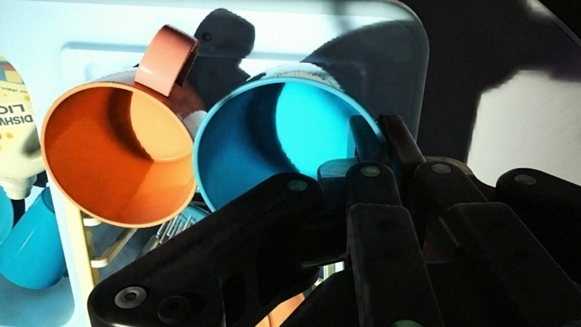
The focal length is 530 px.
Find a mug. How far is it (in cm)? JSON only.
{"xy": [137, 150], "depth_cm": 23.1}
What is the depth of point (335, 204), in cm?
12.5
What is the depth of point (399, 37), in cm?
20.2
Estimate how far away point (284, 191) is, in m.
0.121
